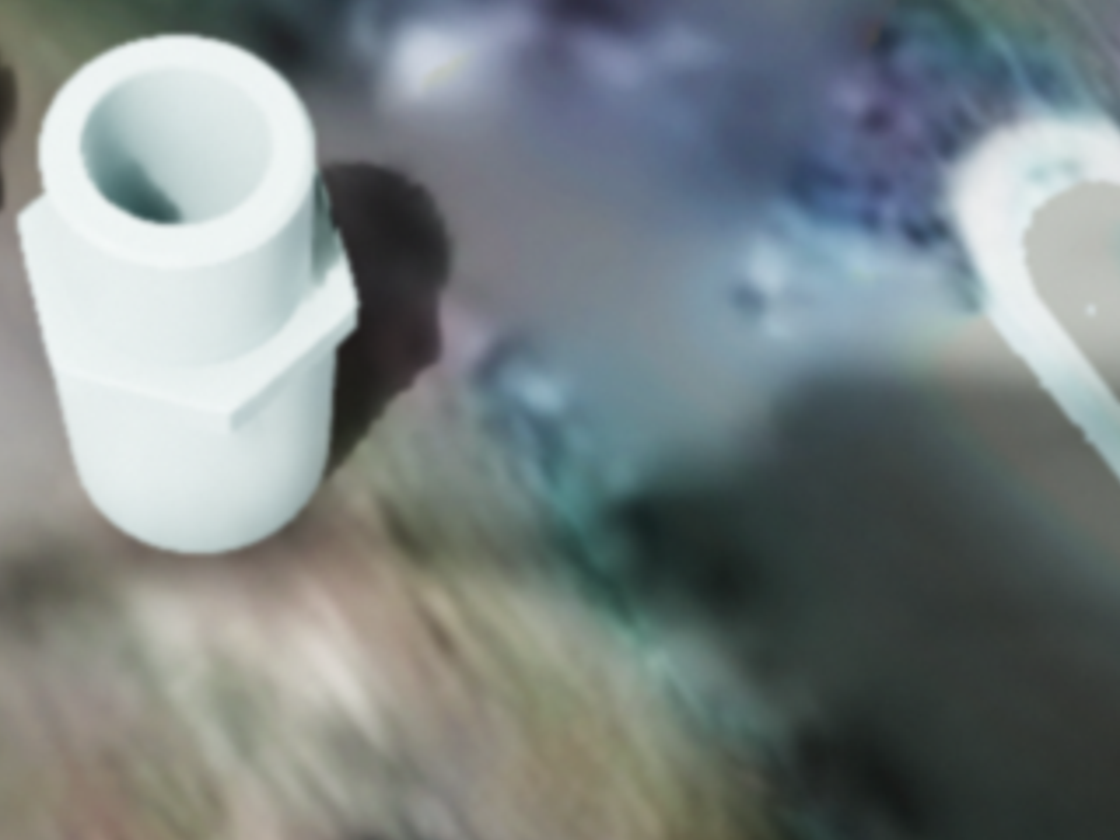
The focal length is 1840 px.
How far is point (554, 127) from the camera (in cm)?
24.4
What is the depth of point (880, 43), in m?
0.25
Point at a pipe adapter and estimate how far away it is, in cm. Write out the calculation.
Position in the image: (173, 187)
Opposite edges: (42, 331), (345, 255)
Apparent size = √((345 − 42)² + (331 − 255)²) = 312 px
Actual size ≈ 3.2 cm
Distance = focal length × actual size ÷ apparent size = 1840 × 3.2 ÷ 312 = 18.9 cm
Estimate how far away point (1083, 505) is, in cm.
22.8
